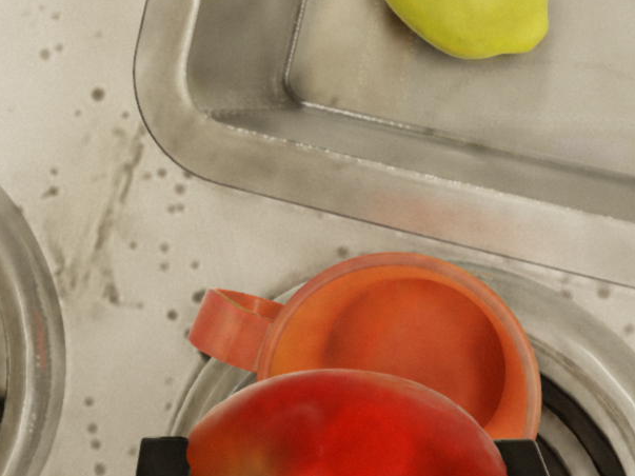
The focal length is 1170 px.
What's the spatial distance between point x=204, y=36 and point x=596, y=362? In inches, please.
5.0 in

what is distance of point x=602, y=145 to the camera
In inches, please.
13.5 in

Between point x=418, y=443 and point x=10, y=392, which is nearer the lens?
point x=418, y=443

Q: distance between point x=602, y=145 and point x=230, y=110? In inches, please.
4.4 in

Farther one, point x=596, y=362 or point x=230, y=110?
point x=230, y=110

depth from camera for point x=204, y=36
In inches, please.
11.9 in

